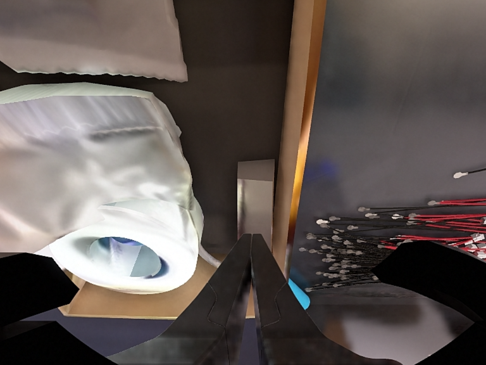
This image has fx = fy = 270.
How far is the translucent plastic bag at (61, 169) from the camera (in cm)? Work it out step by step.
True size ≈ 5.5 cm
Edges: (39, 84), (77, 230)
Size in the image = √((77 − 39)² + (230 − 84)²) = 151 px
Distance = focal length × true size / size in the image = 270 × 5.5 / 151 = 9.8 cm
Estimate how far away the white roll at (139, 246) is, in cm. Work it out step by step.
True size ≈ 6.9 cm
Edges: (51, 251), (199, 243)
Size in the image = √((199 − 51)² + (251 − 243)²) = 148 px
Distance = focal length × true size / size in the image = 270 × 6.9 / 148 = 12.6 cm
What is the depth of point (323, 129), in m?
0.142
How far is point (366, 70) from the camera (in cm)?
12.3
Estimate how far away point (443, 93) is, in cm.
12.9
